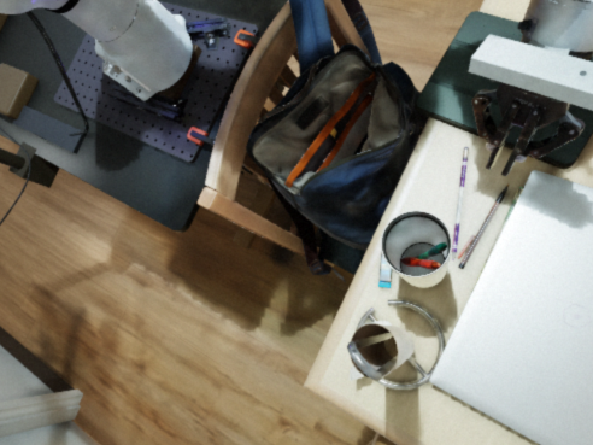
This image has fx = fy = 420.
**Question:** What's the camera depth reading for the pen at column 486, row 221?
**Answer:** roughly 647 millimetres

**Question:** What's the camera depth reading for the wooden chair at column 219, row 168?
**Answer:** roughly 716 millimetres

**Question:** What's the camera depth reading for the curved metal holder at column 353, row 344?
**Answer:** roughly 382 millimetres

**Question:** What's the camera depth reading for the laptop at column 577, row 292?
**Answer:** roughly 578 millimetres

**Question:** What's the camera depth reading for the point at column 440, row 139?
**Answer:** roughly 707 millimetres

